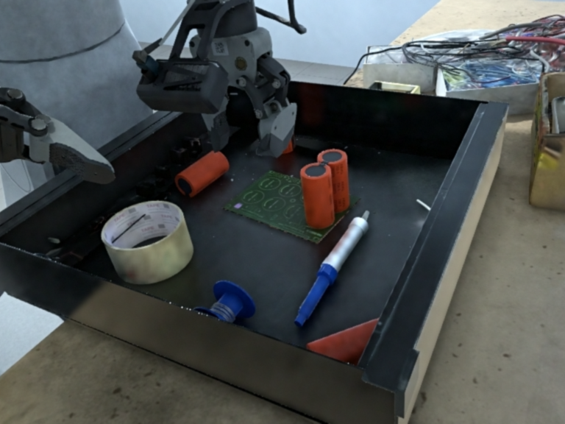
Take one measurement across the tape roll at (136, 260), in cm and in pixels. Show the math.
Real span ≈ 8.5 cm
Edge pixels: (109, 255), (187, 229)
Span in pixels = √((187 - 109)² + (255 - 229)²) = 82 px
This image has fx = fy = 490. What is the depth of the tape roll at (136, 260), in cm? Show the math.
Depth = focal length × real span / span in pixels = 490 × 8.5 / 82 = 50.8 cm
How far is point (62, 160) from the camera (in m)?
0.311
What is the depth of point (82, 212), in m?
0.617
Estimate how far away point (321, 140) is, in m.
0.766
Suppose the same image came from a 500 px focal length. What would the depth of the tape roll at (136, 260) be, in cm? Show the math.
Depth = focal length × real span / span in pixels = 500 × 8.5 / 82 = 51.8 cm
